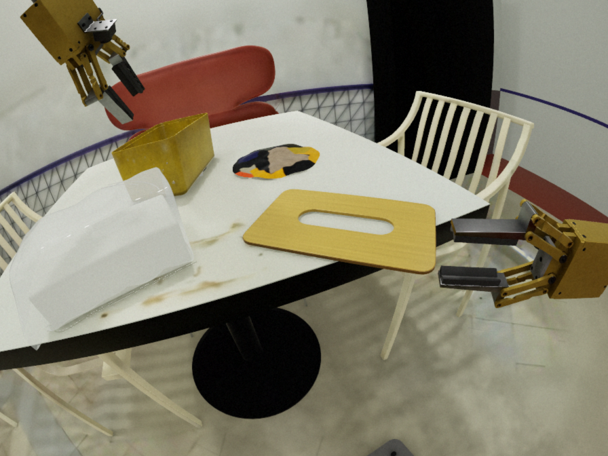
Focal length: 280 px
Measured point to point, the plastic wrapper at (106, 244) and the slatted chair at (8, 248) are 75.4 cm apart.
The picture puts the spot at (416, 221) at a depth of 29.9 cm.
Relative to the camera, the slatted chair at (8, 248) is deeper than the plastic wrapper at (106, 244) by 27.9 cm.
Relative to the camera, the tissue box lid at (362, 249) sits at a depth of 26.9 cm.
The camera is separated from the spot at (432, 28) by 130.5 cm.
